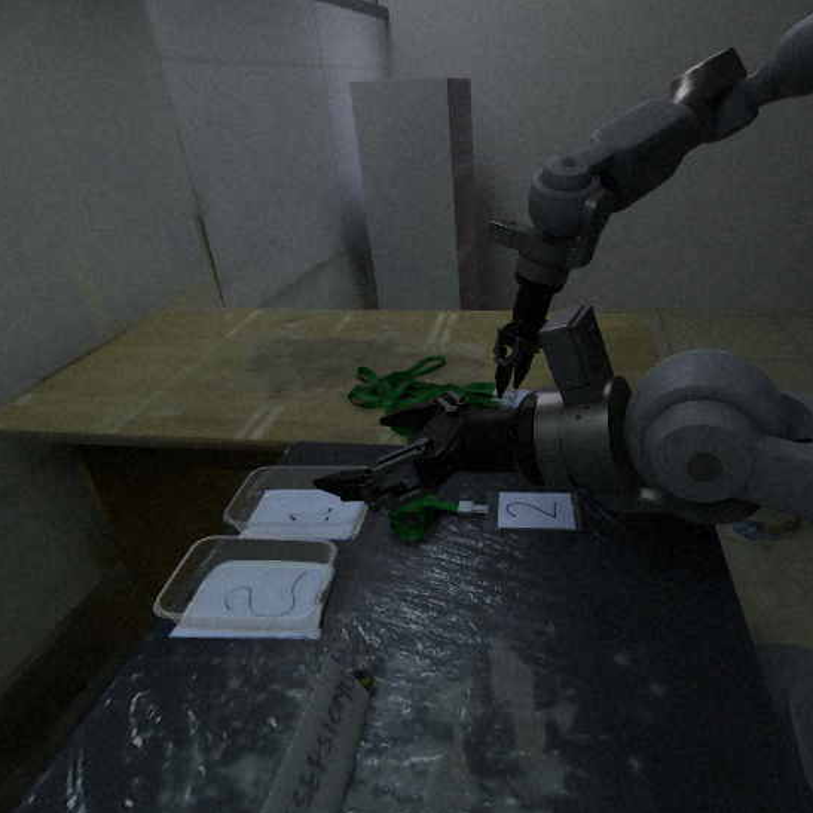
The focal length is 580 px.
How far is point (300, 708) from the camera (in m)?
0.513
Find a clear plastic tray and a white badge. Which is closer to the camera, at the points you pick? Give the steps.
Clear plastic tray: at (287, 575), depth ≈ 65.2 cm
White badge: at (517, 504), depth ≈ 74.3 cm
Depths: 65.2 < 74.3
Closer: clear plastic tray
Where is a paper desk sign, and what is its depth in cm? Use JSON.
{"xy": [306, 776], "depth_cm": 42.0}
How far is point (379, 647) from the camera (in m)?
0.565
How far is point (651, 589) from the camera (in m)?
0.614
